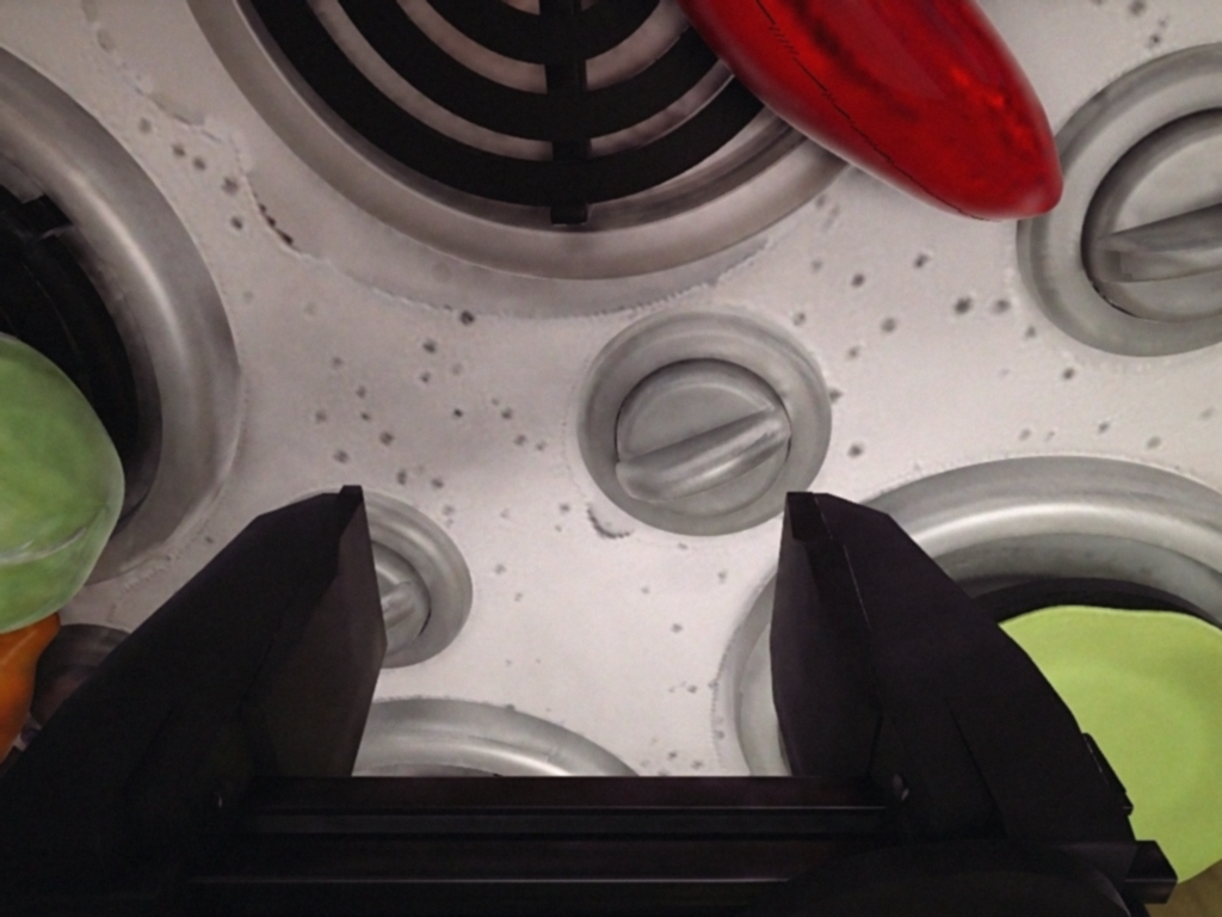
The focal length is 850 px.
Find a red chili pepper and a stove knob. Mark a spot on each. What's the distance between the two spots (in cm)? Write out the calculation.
Red chili pepper: at (971, 133), depth ≈ 11.4 cm
Stove knob: at (722, 437), depth ≈ 16.9 cm
Gap across the image ≈ 4.7 cm
Depth gap = 16.9 - 11.4 = 5.5 cm
Straight-line distance = √(gap across the image² + depth gap²) = √(4.7² + 5.5²) = 7.2 cm
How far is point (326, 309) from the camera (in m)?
0.181
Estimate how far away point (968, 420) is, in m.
0.180
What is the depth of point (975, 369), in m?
0.174
